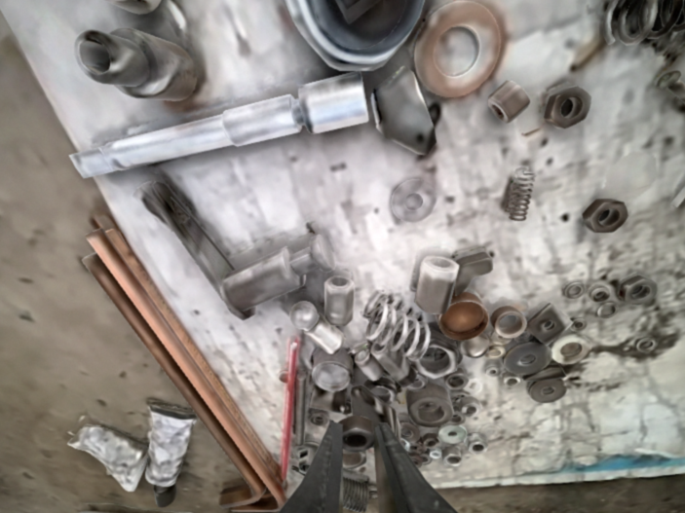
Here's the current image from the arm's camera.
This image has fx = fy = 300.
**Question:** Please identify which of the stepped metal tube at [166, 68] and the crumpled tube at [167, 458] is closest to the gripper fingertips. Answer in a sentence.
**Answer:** Of the stepped metal tube at [166, 68] and the crumpled tube at [167, 458], the manipulator's fingertips sit nearer to the stepped metal tube.

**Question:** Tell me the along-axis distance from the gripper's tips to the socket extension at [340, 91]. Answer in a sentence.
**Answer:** Looking down the gripper's axis, the fingertips are behind the socket extension by 5.3 cm.

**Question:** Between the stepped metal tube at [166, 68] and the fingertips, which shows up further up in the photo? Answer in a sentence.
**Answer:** The stepped metal tube at [166, 68] is further up in the photo.

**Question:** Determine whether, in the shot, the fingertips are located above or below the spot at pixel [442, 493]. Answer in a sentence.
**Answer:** The fingertips appear above the spot at pixel [442, 493] in the shot.

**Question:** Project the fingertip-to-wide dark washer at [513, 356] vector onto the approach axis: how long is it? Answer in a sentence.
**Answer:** The axial distance from the jaws to the wide dark washer at [513, 356] is 5.0 cm.

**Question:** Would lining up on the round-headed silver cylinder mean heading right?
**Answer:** nope

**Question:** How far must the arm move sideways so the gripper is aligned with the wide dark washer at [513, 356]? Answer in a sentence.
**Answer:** Seen from the wrist camera, the wide dark washer at [513, 356] is offset from the fingertips by 8.9 cm to the right.

